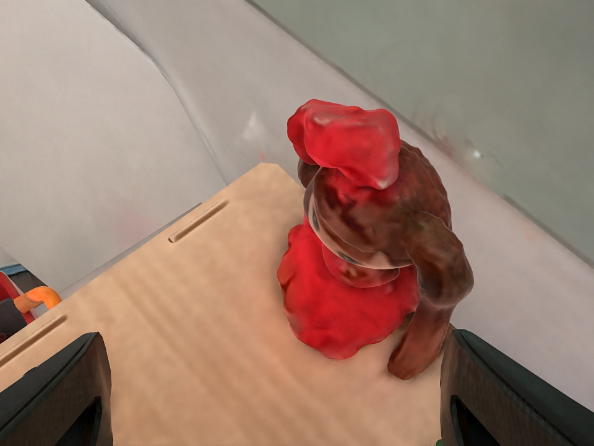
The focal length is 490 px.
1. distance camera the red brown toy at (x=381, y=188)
6.0 in
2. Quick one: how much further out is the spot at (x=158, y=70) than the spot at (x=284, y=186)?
18.3 in
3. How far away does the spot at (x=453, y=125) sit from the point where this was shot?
14.6 in
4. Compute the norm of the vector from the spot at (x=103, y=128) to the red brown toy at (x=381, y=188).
30.3 in
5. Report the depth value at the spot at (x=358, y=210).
6.3 in
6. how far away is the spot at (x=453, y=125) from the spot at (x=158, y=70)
19.7 in
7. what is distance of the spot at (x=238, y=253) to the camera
9.3 in
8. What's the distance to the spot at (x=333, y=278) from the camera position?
8.6 in
